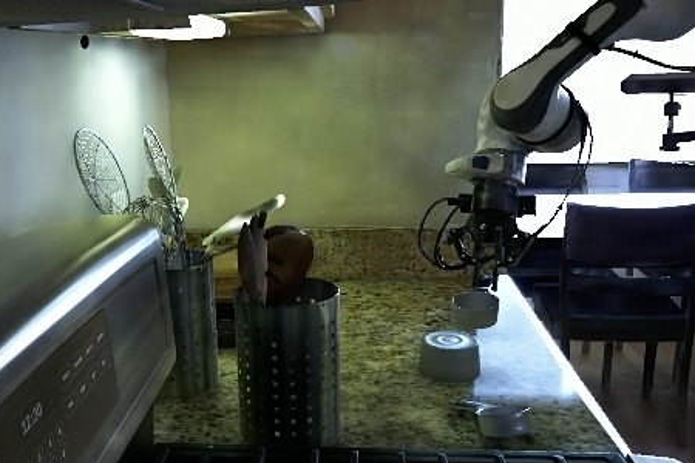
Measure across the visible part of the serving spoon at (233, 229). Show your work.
Real size ~ 12.5 cm
Opposite edges: (205, 250), (280, 194)
Size in the image = sqrt((280 - 205)**2 + (250 - 194)**2) = 94 px
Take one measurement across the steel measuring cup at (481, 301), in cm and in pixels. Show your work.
Real size ~ 7.2 cm
Opposite edges: (452, 301), (500, 301)
Size in the image = 500 - 452 = 48 px
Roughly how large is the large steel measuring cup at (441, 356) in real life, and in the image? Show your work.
Real size ~ 8.0 cm
Opposite edges: (420, 356), (480, 356)
Size in the image = 480 - 420 = 60 px
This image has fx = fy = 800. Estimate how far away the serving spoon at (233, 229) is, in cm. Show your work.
Distance from the camera = focal length * real size / size in the image = 800 * 12.5 / 94 = 106.4 cm
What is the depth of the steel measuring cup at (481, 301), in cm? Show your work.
Distance from the camera = focal length * real size / size in the image = 800 * 7.2 / 48 = 120.0 cm
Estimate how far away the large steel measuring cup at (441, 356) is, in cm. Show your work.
Distance from the camera = focal length * real size / size in the image = 800 * 8.0 / 60 = 106.7 cm
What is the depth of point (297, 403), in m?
0.876
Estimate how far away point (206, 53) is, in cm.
153.5
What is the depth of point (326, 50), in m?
1.500
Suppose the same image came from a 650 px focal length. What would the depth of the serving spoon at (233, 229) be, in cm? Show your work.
Distance from the camera = focal length * real size / size in the image = 650 * 12.5 / 94 = 86.4 cm
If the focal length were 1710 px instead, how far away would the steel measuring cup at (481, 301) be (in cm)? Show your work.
Distance from the camera = focal length * real size / size in the image = 1710 * 7.2 / 48 = 256.5 cm
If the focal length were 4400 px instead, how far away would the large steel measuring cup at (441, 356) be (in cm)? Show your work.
Distance from the camera = focal length * real size / size in the image = 4400 * 8.0 / 60 = 586.7 cm
